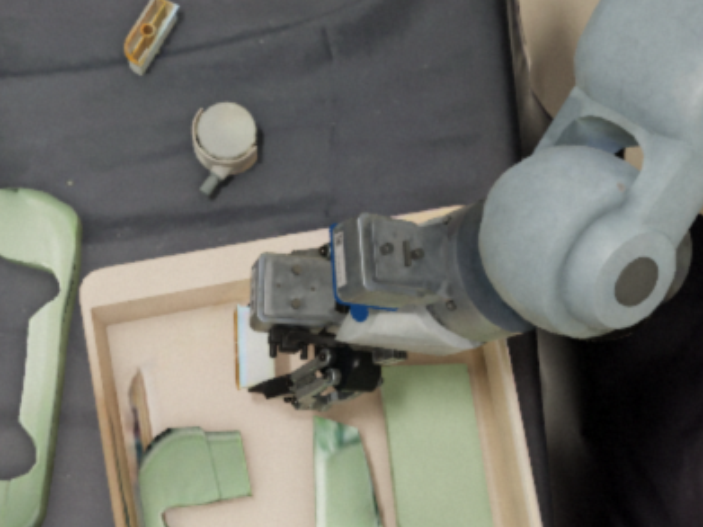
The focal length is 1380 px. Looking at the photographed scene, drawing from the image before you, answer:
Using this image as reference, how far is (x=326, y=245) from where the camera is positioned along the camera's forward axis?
845 mm

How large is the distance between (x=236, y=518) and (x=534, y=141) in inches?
18.33

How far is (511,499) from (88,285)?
33.7 cm

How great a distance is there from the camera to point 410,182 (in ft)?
3.462

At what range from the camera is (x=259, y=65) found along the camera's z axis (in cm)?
106.8

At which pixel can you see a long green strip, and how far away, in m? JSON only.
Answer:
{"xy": [346, 481], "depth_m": 0.949}

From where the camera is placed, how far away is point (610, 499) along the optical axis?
47.64 inches

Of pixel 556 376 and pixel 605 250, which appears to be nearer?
pixel 605 250

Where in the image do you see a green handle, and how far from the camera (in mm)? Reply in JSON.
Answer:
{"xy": [54, 250], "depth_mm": 996}

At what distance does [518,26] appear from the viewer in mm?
1155

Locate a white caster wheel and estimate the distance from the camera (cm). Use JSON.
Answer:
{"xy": [232, 153], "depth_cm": 101.0}

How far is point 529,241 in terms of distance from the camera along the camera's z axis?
2.159 feet

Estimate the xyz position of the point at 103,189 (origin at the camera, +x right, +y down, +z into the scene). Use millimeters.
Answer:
(-183, -54, 1032)

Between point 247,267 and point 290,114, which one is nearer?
point 247,267

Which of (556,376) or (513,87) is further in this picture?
(556,376)

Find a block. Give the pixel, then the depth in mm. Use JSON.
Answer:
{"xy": [160, 18], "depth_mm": 1057}

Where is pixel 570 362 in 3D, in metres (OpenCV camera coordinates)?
(0.200, 0.090, 1.250)

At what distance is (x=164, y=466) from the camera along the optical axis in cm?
95.5

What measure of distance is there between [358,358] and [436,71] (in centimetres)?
33.9

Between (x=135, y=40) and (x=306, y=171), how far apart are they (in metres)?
0.162

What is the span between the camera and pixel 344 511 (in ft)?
3.099
